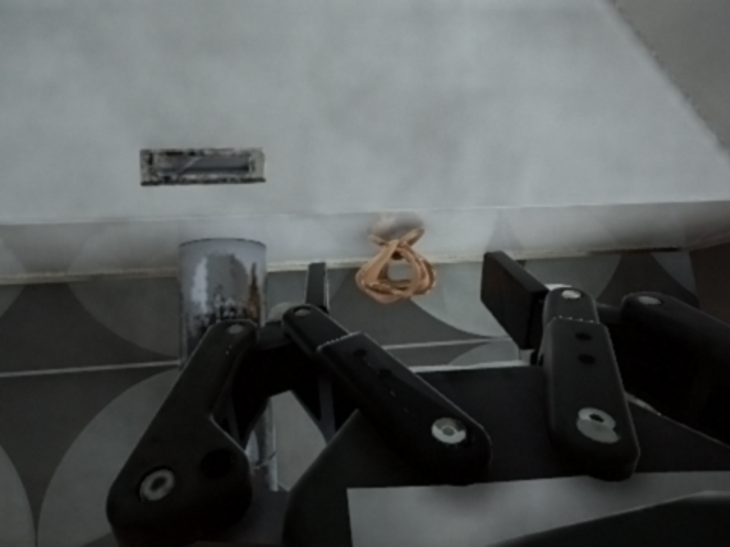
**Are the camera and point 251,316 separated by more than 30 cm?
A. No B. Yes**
A.

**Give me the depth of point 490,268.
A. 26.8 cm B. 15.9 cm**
B.

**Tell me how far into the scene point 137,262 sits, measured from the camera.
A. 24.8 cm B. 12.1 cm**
A.

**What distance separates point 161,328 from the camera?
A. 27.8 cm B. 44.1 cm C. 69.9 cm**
A.

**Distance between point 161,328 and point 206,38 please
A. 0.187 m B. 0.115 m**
A.

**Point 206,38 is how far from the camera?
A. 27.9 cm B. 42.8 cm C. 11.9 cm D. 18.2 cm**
D.

